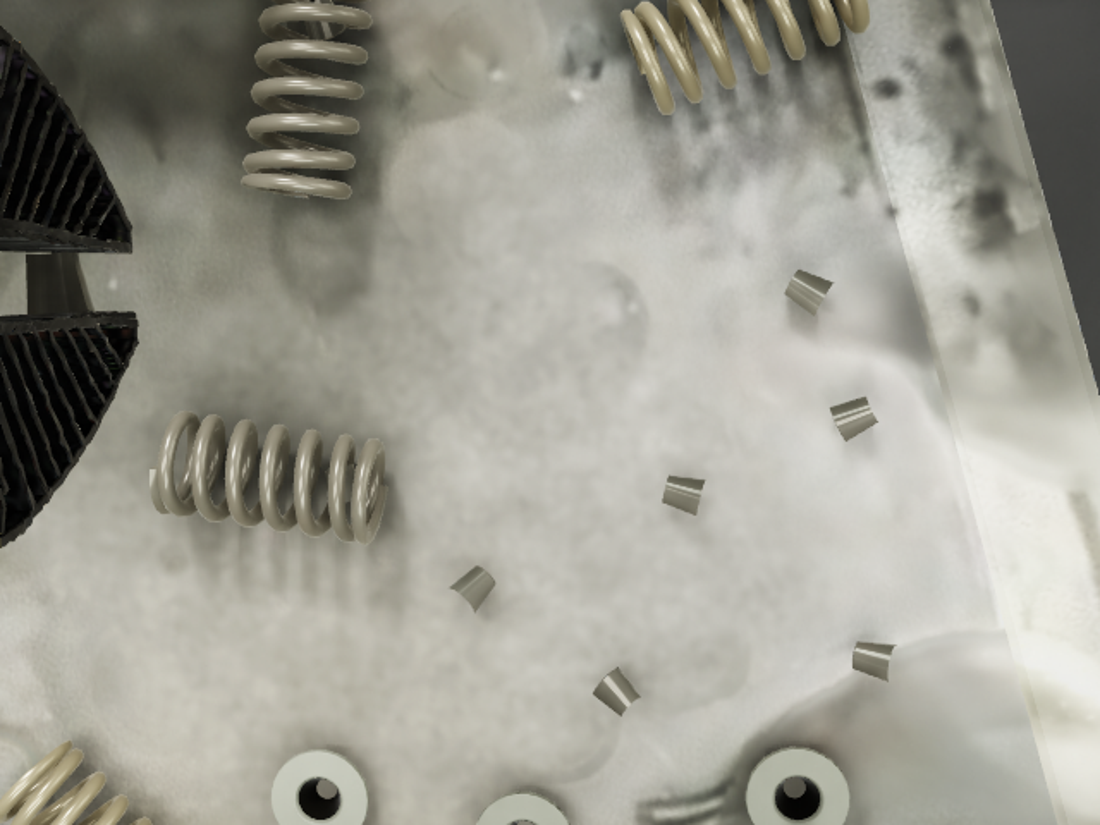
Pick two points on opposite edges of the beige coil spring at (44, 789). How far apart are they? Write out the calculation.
Physical size: about 1.7 cm
Opposite edges: (27, 772), (75, 820)
Size in pixels = sqrt((75 - 27)^2 + (820 - 772)^2) = 68 px
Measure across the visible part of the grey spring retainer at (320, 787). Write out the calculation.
Physical size: about 2.5 cm
Opposite edges: (271, 787), (367, 787)
Size in pixels = 367 - 271 = 96 px
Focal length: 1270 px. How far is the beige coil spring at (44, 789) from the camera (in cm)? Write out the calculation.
Distance = focal length * physical size / size in pixels = 1270 * 1.7 / 68 = 31.8 cm
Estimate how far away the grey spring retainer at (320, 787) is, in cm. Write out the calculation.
Distance = focal length * physical size / size in pixels = 1270 * 2.5 / 96 = 33.1 cm
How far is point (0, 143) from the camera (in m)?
0.150
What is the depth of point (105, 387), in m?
0.179
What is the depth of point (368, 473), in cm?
29.9
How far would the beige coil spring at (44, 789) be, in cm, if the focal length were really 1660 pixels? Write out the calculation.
Distance = focal length * physical size / size in pixels = 1660 * 1.7 / 68 = 41.5 cm
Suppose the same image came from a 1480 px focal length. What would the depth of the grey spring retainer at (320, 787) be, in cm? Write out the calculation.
Distance = focal length * physical size / size in pixels = 1480 * 2.5 / 96 = 38.5 cm
